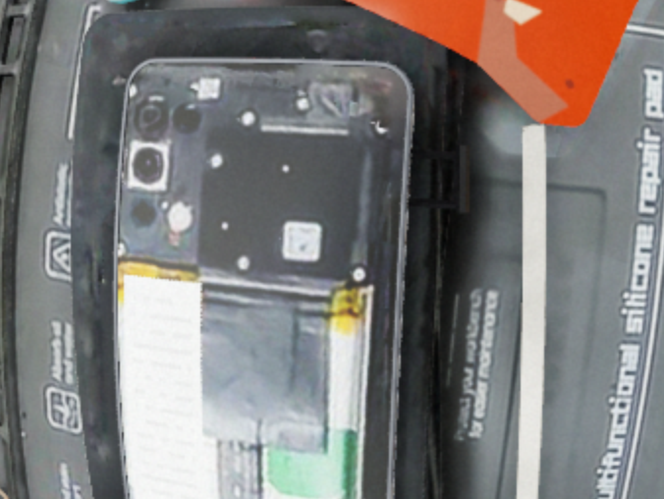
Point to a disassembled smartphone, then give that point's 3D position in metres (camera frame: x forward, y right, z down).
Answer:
(221, 423), at (0.149, -0.029, 0.045)

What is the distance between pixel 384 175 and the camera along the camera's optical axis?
0.450ft

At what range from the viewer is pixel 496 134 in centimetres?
15.0

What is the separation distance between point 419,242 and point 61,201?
11.0cm

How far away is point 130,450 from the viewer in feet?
0.509

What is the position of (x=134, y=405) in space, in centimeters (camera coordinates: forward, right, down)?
(15.4, -5.4, 4.2)

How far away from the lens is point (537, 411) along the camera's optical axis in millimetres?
150

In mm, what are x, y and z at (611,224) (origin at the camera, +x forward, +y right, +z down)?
(146, 74, -6)

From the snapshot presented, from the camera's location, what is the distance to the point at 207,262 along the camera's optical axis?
14.6cm

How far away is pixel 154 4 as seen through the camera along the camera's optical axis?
0.539 ft

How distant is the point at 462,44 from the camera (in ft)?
0.451

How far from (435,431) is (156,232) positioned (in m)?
0.088

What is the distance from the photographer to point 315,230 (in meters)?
0.141

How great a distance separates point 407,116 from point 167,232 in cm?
6.6

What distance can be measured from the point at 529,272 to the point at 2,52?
0.585 ft

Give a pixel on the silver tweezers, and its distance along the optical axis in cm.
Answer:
(539,260), 14.7 cm
